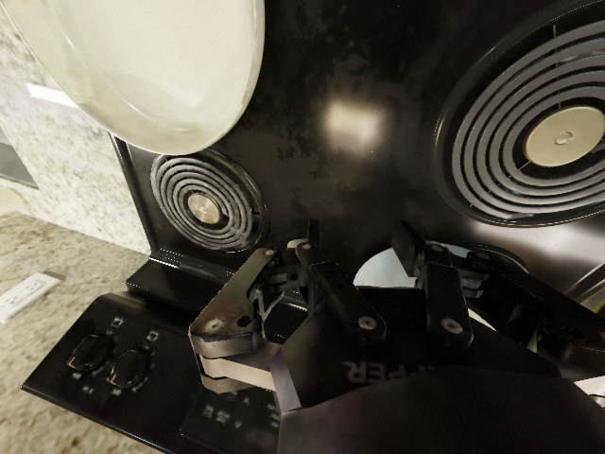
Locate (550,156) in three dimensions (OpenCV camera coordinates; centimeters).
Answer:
(25.3, -7.2, 24.1)

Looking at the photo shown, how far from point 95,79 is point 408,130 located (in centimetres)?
40.6

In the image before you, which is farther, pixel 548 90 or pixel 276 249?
pixel 548 90

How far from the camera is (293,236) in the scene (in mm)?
415

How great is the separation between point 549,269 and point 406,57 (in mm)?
336

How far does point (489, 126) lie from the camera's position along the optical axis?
0.785ft

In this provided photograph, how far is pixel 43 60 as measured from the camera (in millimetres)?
277

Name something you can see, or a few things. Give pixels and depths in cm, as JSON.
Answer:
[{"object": "range knob", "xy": [93, 352], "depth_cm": 37.9}]

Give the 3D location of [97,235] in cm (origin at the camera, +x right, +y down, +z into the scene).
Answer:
(-60.8, 2.7, 70.4)

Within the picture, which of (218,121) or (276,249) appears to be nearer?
(276,249)

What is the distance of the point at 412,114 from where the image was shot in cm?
26.2

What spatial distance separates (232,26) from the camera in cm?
24.4

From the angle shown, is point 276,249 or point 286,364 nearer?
point 286,364

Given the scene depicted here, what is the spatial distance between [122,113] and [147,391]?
1.343ft

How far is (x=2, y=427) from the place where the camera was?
383 millimetres

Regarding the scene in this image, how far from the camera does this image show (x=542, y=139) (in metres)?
0.235

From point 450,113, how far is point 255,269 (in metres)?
0.266

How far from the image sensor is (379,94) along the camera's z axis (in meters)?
0.259
